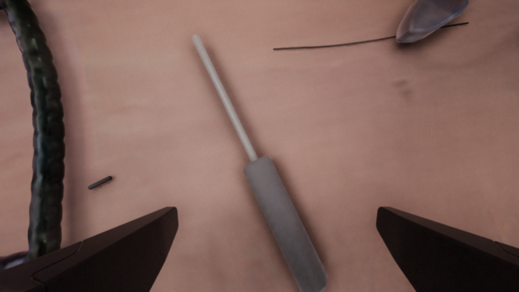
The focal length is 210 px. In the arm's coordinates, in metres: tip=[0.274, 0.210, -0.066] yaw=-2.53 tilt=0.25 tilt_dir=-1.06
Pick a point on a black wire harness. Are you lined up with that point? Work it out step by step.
Black wire harness: pixel (49, 190)
Where the gripper would land: (274, 211)
Gap right in the picture ≈ -0.112 m
Gap up in the picture ≈ 0.010 m
Picture right, in the arm's axes = (cos(yaw), sin(yaw)) = (cos(-2.53), sin(-2.53)) = (-0.819, -0.574)
Picture up, in the arm's axes = (-sin(yaw), cos(yaw)) = (0.574, -0.819)
Move = gap right × picture right + gap up × picture up = -0.112 × (-0.819, -0.574) + 0.010 × (0.574, -0.819) = (0.097, 0.056) m
New position = tip + move = (0.274, 0.210) + (0.097, 0.056) = (0.371, 0.266) m
Length of the move = √(0.097² + 0.056²) = 0.112 m
Lined up (within 0.02 m)? 0.112 ≥ 0.02, so no
